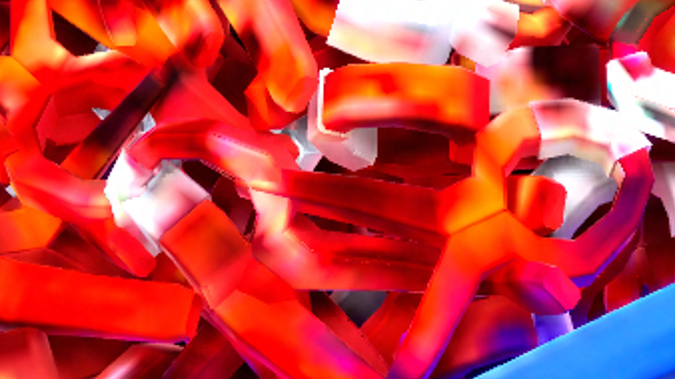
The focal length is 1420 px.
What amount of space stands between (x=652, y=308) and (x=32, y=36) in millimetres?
144

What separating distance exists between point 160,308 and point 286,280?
0.085 feet

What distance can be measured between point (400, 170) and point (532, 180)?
3.8 centimetres

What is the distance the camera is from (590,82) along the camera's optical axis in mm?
290

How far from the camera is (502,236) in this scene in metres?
0.28

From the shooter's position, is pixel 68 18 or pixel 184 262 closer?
pixel 184 262

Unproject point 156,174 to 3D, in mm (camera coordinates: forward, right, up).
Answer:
(293, -37, 3)

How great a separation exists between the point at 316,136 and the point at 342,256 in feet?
0.08

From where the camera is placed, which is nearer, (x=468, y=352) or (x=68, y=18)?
(x=468, y=352)

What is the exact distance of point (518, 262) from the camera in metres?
0.28

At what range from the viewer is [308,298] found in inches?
12.00

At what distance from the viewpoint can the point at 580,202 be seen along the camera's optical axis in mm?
292

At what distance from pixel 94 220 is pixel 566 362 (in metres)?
0.11

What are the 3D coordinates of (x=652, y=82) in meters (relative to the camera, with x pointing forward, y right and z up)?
(0.275, 0.061, 0.021)

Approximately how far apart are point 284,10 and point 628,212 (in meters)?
0.08

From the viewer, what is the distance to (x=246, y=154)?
0.932ft

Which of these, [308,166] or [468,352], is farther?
[308,166]

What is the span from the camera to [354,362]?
28.0cm

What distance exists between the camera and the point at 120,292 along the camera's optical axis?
29.5 centimetres

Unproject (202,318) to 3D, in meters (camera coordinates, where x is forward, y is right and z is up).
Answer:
(0.315, -0.030, -0.028)

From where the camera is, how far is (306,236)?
293mm
